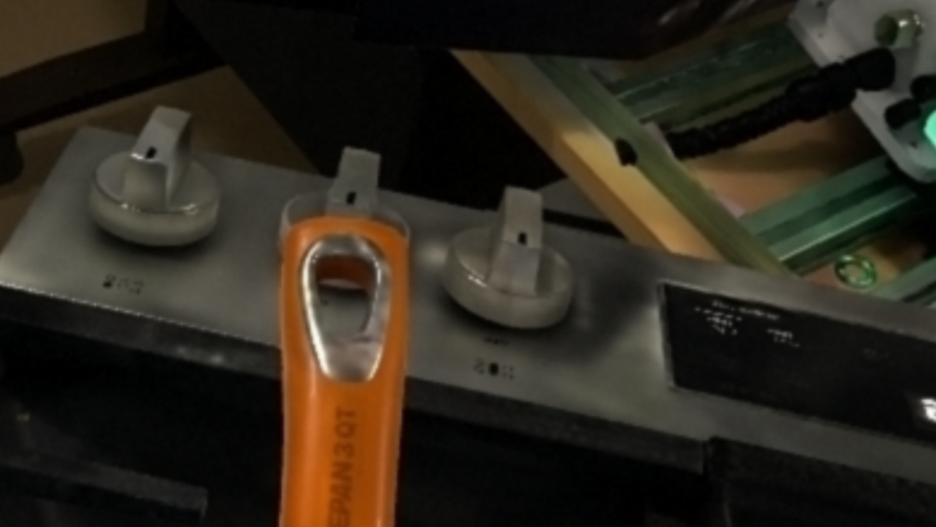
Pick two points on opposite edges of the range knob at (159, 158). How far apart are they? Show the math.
Real size ~ 5.7 cm
Opposite edges: (147, 245), (167, 108)
Size in the image = sqrt((167 - 147)**2 + (245 - 108)**2) = 138 px
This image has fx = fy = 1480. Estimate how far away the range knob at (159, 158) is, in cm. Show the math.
Distance from the camera = focal length * real size / size in the image = 1480 * 5.7 / 138 = 61.1 cm
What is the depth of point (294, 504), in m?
0.28
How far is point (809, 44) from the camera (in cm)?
93.8
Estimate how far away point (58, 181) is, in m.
0.61
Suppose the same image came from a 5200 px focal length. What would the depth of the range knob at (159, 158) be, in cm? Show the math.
Distance from the camera = focal length * real size / size in the image = 5200 * 5.7 / 138 = 214.8 cm
